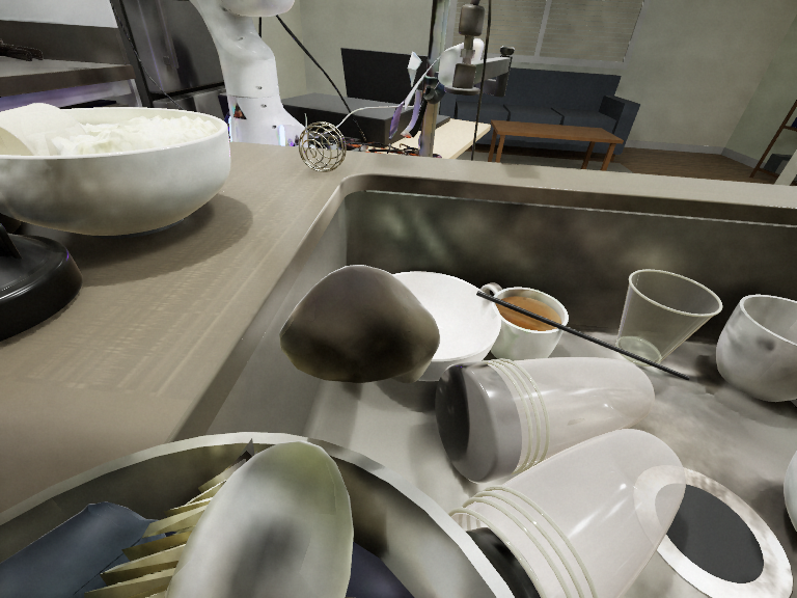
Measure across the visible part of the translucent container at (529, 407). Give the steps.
Actual size ~ 20.7 cm
Edges: (439, 431), (648, 378)
Size in pixels = sqrt((648 - 439)**2 + (431 - 378)**2) = 216 px
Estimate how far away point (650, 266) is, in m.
0.46
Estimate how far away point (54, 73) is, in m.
1.01
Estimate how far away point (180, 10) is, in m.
1.40
